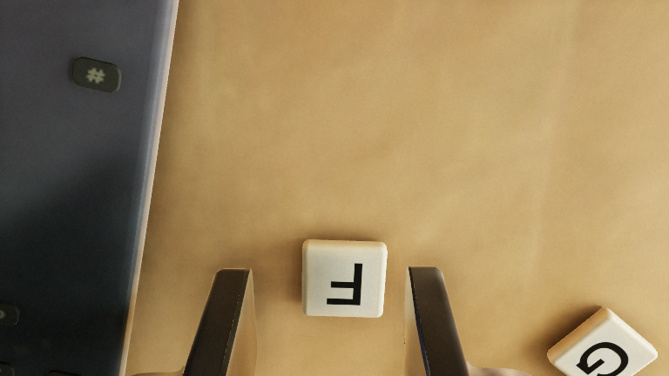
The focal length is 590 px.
Q: Depth to the letter tile at pixel (336, 272), please. [centimetres]
A: 13.1 cm
Q: distance from camera to the surface at (418, 235)? [centimetres]
A: 13.2 cm
Q: How much is the distance from the letter tile at pixel (336, 272) to the surface at (64, 82)? [centimetres]
A: 6.7 cm
